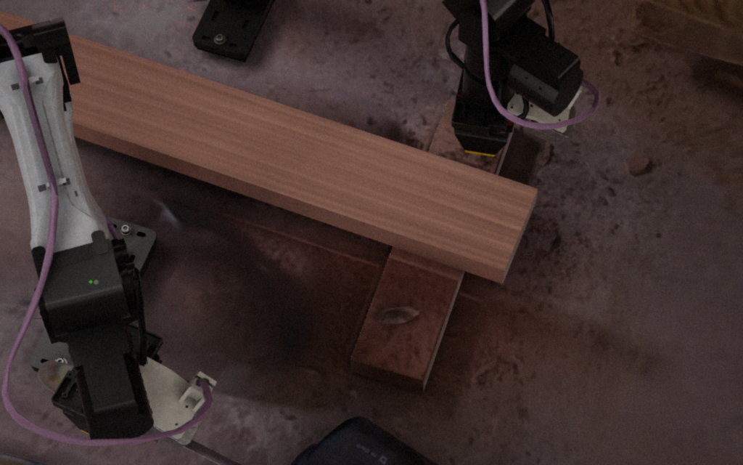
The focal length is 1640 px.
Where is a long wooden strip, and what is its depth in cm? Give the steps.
Position in the image: (352, 185)
Opposite edges: (272, 204), (303, 111)
Apparent size = sqrt((303 - 272)**2 + (204 - 111)**2) = 98 px
Physical size ~ 11.8 cm
Distance from the camera = focal length * physical size / apparent size = 1640 * 11.8 / 98 = 197.5 cm
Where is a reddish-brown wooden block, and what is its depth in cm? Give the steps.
Position in the image: (416, 277)
Opposite edges: (384, 381), (427, 258)
Apparent size = sqrt((427 - 384)**2 + (381 - 258)**2) = 130 px
Physical size ~ 14.9 cm
Distance from the camera = focal length * physical size / apparent size = 1640 * 14.9 / 130 = 188.0 cm
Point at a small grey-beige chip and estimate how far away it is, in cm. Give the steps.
Position in the image: (399, 314)
Opposite edges: (376, 318), (418, 313)
Apparent size = sqrt((418 - 376)**2 + (318 - 313)**2) = 42 px
Physical size ~ 4.6 cm
Distance from the camera = focal length * physical size / apparent size = 1640 * 4.6 / 42 = 179.6 cm
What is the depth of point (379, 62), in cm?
199.7
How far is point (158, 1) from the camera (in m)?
2.049
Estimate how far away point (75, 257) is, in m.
1.389
